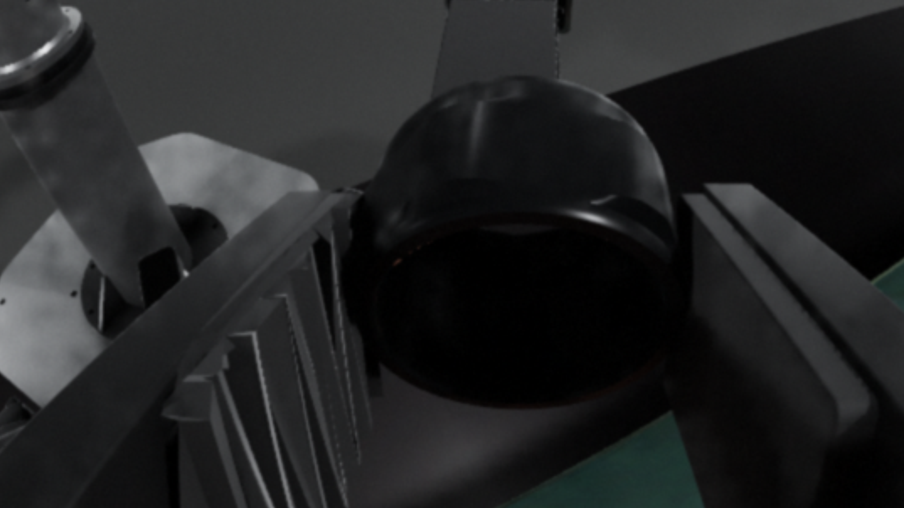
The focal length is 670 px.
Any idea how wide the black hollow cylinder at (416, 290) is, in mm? About 35 millimetres, judging by the image.
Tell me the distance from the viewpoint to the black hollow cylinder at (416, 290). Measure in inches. 3.5 inches from the camera.
